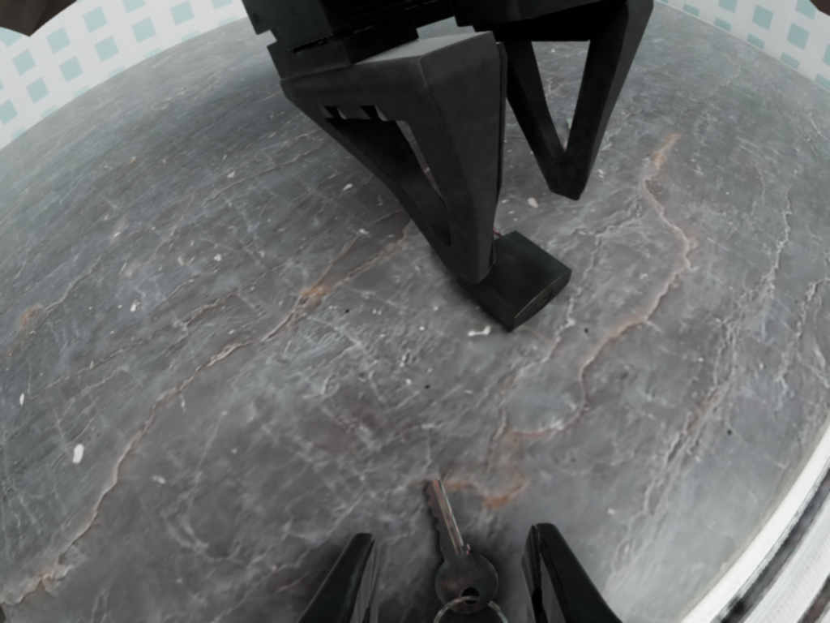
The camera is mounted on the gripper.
[INFO] fingertip distance (the spot at pixel (x=339, y=411)): 62 millimetres
[INFO] camera depth of the spot at pixel (x=568, y=358): 140 millimetres
[INFO] the spot at pixel (x=317, y=552) fingertip range: 44 millimetres
[INFO] up-down alignment to the spot at pixel (x=568, y=358), tool frame: Up: 18 millimetres
[INFO] L/R of the spot at pixel (x=568, y=358) w.r.t. gripper: Right
